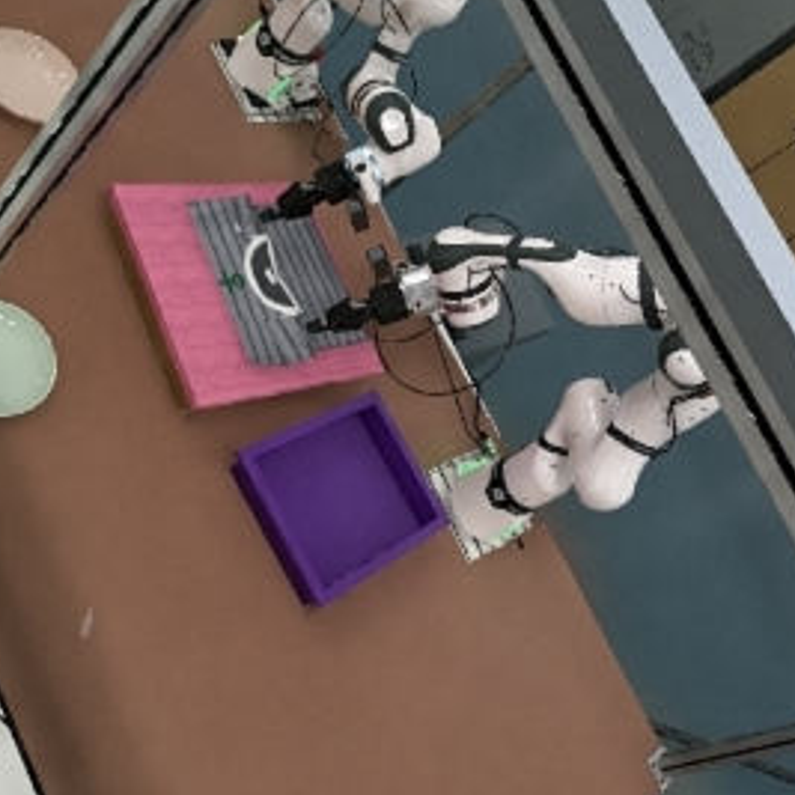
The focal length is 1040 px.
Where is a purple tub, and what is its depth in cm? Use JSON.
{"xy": [334, 522], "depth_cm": 188.7}
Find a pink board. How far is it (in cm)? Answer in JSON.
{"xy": [141, 227], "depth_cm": 179.3}
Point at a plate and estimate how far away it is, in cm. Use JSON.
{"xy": [31, 61], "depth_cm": 190.7}
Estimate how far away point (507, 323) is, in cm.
273.5
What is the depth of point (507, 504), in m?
2.004
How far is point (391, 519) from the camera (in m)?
1.979
